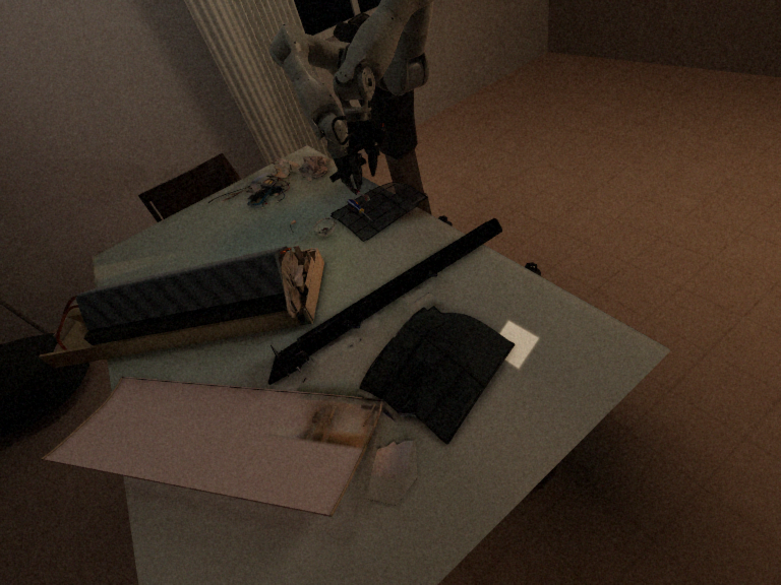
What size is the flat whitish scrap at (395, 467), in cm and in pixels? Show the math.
Physical size ≈ 12.3 cm
Edge pixels: (387, 503), (401, 443)
Size in pixels = √((401 − 387)² + (503 − 443)²) = 62 px
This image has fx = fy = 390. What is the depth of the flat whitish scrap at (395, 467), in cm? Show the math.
Depth = focal length × physical size ÷ size in pixels = 390 × 12.3 ÷ 62 = 77.4 cm
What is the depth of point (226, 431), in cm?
97.9
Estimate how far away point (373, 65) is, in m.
1.043
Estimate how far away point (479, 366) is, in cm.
93.3
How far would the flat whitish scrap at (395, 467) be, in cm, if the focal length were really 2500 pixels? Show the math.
Depth = focal length × physical size ÷ size in pixels = 2500 × 12.3 ÷ 62 = 496.0 cm
